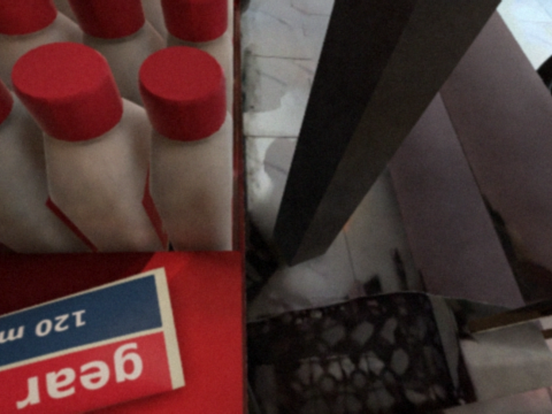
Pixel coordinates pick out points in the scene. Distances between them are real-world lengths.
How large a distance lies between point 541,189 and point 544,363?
1.300ft

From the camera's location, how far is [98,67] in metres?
0.109

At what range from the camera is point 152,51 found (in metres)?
0.167

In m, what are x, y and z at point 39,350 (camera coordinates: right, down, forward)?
(-0.092, 0.056, 0.124)

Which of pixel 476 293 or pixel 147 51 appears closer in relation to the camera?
pixel 147 51

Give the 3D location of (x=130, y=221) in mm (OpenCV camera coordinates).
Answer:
(-66, 7, 145)

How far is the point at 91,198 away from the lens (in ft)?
0.421

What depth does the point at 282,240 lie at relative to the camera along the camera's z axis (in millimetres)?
1002

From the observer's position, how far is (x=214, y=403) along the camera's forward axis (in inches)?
5.52

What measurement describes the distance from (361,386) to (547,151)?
0.747m

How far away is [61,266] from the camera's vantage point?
6.35 inches

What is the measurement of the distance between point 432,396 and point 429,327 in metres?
0.140

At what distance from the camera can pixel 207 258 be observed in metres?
0.173

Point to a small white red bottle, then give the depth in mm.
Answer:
(188, 163), 128 mm

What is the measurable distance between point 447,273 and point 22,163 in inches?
43.95

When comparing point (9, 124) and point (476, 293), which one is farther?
point (476, 293)

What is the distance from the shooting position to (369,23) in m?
0.386

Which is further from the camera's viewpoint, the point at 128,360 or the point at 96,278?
the point at 96,278
